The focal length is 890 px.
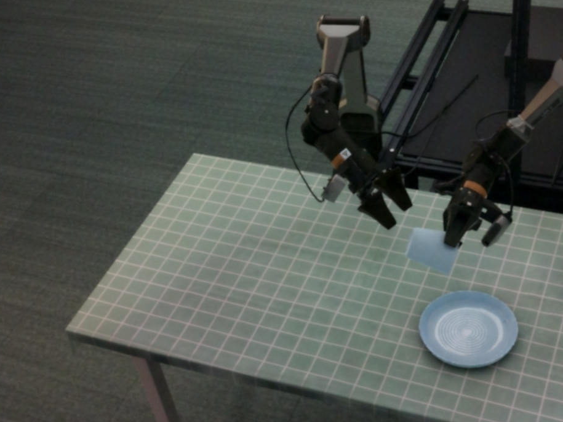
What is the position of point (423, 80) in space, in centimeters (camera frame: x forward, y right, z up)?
(234.7, 37.4, 34.2)

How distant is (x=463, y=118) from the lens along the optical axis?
2.237m

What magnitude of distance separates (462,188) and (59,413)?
1.535m

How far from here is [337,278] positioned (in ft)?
6.091

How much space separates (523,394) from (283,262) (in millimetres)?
575

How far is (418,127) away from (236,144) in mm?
1350

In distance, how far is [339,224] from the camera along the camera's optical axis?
1976mm

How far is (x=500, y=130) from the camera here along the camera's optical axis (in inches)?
65.32

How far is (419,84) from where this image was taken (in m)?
2.334

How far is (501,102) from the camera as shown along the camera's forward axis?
2.265m

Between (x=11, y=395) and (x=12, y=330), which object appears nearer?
(x=11, y=395)

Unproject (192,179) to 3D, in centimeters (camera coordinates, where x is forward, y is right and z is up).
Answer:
(216.0, -21.5, 7.5)

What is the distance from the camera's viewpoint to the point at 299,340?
5.734 ft

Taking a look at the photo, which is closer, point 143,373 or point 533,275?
point 533,275

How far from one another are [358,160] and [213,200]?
0.582m

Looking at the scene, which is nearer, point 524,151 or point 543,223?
point 543,223

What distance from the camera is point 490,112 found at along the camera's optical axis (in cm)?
224.1
